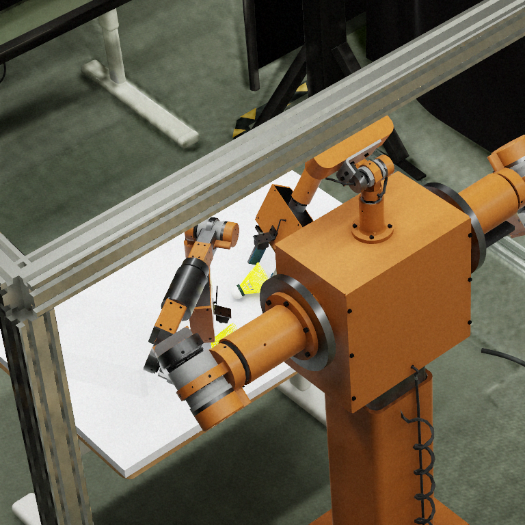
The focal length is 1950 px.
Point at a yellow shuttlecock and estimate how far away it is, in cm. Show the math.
Pixel: (238, 292)
Endpoints: (237, 298), (264, 271)
Size in pixels = √((264 − 237)² + (298 − 271)²) = 38 px
Real size ≈ 7.9 cm
Distance from the camera = focal length × real size ÷ size in pixels = 1950 × 7.9 ÷ 38 = 405.4 cm
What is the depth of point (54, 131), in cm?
542.0
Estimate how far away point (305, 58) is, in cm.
519.6
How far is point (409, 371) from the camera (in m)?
3.216
